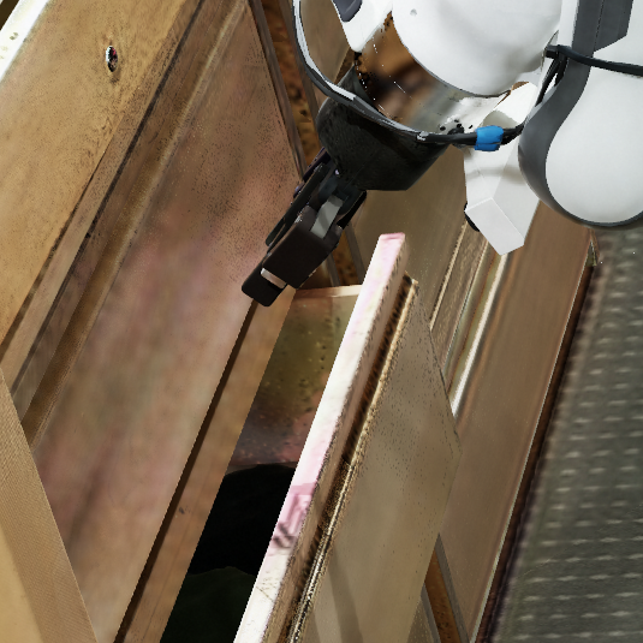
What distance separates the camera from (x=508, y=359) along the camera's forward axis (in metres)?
3.049

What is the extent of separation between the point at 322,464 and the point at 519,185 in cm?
31.0

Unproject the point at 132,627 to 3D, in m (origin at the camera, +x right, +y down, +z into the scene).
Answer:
(-0.116, 0.189, 2.158)

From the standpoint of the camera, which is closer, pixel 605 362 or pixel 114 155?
pixel 114 155

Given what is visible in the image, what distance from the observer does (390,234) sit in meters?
2.555

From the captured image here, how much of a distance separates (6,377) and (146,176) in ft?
0.982

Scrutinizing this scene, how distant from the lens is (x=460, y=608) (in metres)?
2.859

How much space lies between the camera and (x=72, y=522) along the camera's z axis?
2.082m

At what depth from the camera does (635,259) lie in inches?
132.77

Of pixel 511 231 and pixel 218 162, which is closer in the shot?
pixel 511 231

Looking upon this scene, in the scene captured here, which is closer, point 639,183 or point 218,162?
point 639,183

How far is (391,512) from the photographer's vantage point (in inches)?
97.06

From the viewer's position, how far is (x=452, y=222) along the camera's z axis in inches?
114.86

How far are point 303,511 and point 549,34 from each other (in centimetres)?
41.1

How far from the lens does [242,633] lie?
2191 millimetres

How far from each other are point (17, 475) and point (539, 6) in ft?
1.358

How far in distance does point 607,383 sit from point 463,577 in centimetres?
39.6

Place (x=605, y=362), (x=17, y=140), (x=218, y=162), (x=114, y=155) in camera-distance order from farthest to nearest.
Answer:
(x=605, y=362), (x=218, y=162), (x=114, y=155), (x=17, y=140)

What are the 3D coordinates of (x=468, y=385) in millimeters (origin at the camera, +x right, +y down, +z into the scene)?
(122, 53, 2925)

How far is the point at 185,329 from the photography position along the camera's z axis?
2.295 metres

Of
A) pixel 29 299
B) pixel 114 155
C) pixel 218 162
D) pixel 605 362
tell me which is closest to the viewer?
pixel 29 299

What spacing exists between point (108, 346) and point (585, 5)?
410 mm

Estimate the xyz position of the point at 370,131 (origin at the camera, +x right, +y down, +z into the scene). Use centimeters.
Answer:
(2.9, -11.3, 209.2)
